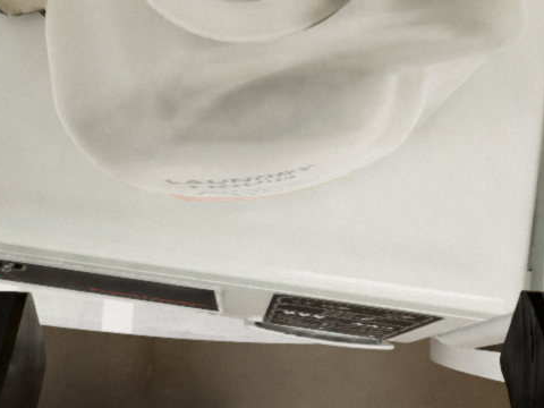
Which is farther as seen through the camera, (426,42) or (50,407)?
(50,407)

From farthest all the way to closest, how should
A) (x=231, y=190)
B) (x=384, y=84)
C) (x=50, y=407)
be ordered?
(x=50, y=407) → (x=231, y=190) → (x=384, y=84)

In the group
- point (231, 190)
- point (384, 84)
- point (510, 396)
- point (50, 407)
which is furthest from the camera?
point (50, 407)

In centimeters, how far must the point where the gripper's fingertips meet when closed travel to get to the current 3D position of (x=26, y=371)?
4.9

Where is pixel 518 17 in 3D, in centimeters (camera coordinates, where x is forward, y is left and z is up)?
(23.1, -7.2, 5.5)

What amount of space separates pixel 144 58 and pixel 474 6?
3.60 inches

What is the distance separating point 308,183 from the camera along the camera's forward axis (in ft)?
1.217

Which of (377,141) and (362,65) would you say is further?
(377,141)

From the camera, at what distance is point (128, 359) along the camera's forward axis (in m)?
1.551

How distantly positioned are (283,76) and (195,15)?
0.054 metres

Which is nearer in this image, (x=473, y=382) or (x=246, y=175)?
(x=246, y=175)

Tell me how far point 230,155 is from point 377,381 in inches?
53.88

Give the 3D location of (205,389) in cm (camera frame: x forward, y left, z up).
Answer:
(155.2, 13.3, -37.2)

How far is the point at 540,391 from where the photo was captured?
0.129 m

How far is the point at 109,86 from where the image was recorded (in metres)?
0.239

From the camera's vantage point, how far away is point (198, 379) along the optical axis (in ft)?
5.095

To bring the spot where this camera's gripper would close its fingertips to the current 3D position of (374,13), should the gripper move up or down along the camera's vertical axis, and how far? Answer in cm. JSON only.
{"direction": "up", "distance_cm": 6.5}

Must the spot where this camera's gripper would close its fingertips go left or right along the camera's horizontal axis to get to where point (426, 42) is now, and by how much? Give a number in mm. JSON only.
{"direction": "right", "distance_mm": 43}

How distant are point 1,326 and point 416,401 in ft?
4.989

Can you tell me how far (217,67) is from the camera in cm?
20.8

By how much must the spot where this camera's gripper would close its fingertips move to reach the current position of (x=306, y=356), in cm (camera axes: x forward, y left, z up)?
(140.9, -6.9, -29.1)

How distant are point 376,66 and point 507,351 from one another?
0.376ft

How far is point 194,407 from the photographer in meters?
1.549

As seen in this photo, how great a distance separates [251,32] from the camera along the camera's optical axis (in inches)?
6.95

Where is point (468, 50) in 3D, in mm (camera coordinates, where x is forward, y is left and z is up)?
(231, -58, 45)

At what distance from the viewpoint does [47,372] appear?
154.5cm

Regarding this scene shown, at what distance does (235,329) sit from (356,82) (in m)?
0.590
